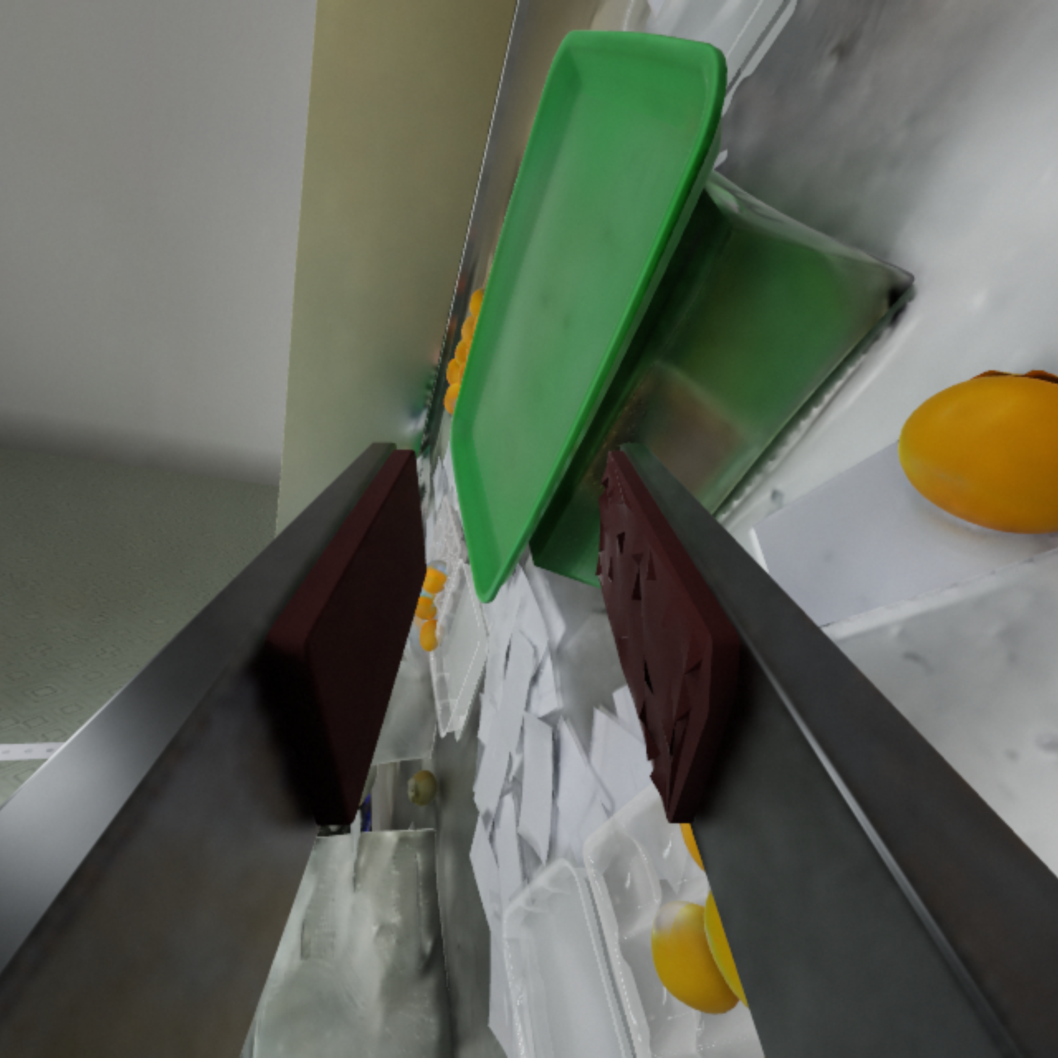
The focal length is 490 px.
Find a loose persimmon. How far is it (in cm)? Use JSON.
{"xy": [1030, 475], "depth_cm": 13.7}
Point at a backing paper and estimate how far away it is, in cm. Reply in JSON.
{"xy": [490, 791], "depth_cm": 54.9}
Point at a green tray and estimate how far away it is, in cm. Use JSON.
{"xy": [543, 367], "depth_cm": 31.1}
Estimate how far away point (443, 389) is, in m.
1.120
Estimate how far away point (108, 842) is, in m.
0.021
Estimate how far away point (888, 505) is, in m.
0.207
